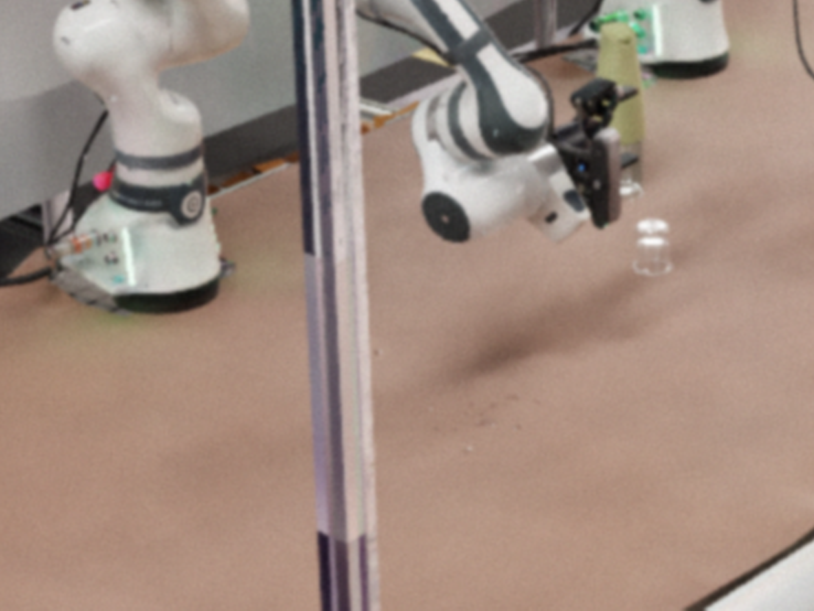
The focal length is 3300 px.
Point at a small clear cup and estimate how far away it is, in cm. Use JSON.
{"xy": [660, 259], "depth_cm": 424.8}
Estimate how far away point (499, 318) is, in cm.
415.4
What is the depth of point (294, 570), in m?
3.583
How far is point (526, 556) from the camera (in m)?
3.586
